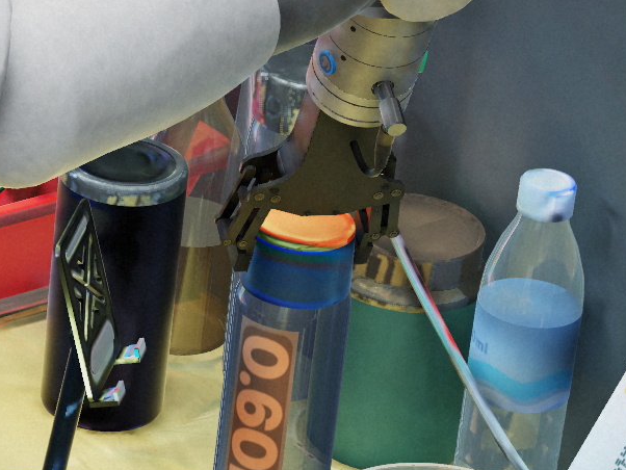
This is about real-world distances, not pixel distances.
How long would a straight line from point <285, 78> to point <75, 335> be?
0.8 feet
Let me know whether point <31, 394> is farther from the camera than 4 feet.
yes
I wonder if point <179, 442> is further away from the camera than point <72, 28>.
yes
